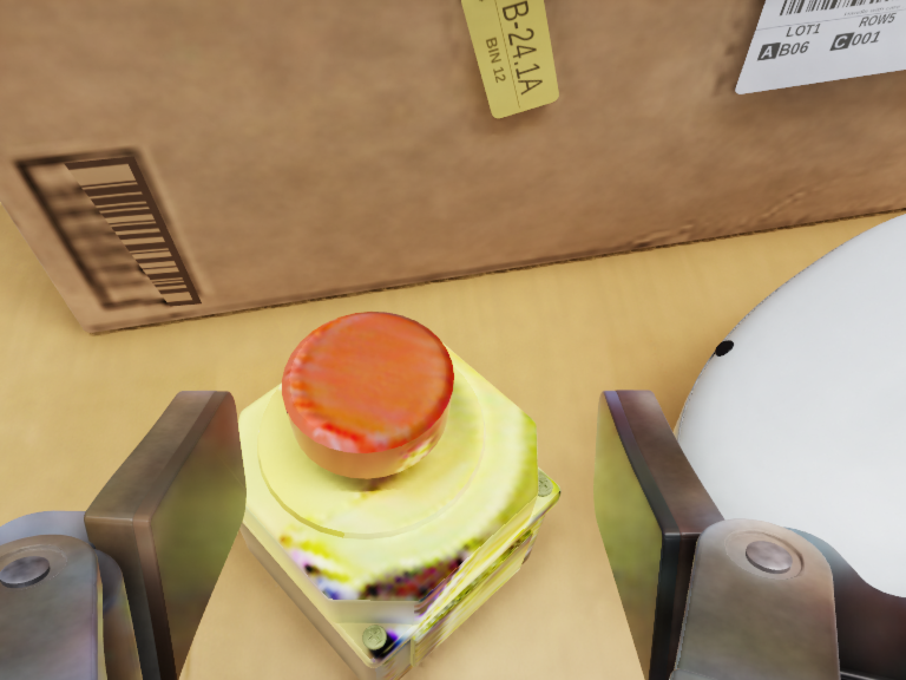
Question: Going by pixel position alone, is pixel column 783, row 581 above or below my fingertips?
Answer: below

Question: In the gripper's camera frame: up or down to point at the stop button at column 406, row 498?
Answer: down

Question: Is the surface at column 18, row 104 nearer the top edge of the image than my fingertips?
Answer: yes

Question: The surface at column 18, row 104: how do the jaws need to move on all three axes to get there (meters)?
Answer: 0.119 left; 0.037 up; 0.125 forward

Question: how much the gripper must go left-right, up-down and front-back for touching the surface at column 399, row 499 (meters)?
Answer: 0.008 left; 0.050 down; 0.056 forward

